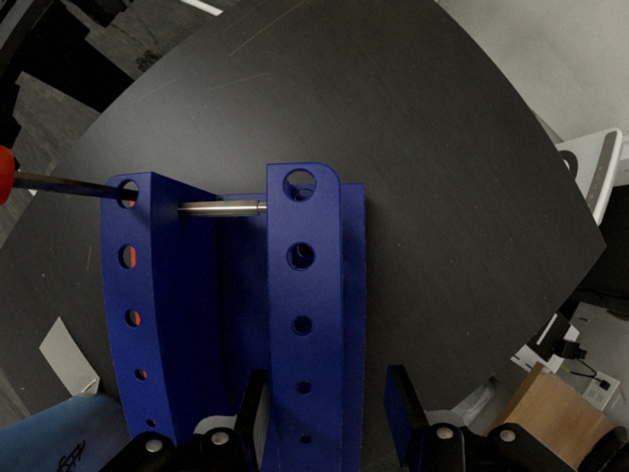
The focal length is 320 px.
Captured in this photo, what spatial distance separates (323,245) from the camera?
0.101m

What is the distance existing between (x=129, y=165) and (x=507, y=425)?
0.759 ft

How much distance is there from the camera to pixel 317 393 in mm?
102

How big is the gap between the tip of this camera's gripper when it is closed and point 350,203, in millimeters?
80

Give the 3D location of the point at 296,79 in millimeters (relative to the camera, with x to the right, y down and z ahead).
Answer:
(-11, -95, 179)

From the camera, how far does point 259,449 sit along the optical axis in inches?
3.46

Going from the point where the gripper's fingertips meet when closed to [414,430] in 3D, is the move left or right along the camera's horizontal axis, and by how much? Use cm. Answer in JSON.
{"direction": "right", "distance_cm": 2.4}

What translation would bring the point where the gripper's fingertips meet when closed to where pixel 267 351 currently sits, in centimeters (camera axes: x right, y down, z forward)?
(-3.3, 0.7, 5.5)

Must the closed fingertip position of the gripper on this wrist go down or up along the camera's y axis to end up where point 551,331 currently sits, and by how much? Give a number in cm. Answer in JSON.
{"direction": "down", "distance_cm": 23.1}

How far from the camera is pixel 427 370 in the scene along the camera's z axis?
0.180 metres

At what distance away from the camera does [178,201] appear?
0.125m

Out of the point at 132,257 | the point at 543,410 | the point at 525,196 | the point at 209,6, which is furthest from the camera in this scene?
the point at 209,6

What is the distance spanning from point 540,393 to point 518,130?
0.512 m

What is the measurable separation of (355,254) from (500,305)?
0.111 meters

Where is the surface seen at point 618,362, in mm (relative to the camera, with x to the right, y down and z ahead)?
(1038, 432, 679)

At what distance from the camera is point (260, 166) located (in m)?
0.180

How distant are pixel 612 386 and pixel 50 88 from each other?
2717mm

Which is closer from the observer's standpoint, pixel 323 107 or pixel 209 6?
pixel 323 107

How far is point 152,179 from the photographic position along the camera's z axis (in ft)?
0.335

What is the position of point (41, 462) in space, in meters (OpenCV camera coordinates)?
(-0.138, 0.115, 0.090)

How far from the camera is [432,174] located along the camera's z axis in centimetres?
17.9

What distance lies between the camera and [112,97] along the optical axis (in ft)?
1.511

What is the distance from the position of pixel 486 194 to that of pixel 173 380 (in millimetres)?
195

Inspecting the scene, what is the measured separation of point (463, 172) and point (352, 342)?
0.120m

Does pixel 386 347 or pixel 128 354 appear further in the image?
pixel 386 347

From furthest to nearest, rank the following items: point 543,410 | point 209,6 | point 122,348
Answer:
point 209,6, point 543,410, point 122,348

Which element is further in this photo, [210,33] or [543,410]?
[543,410]
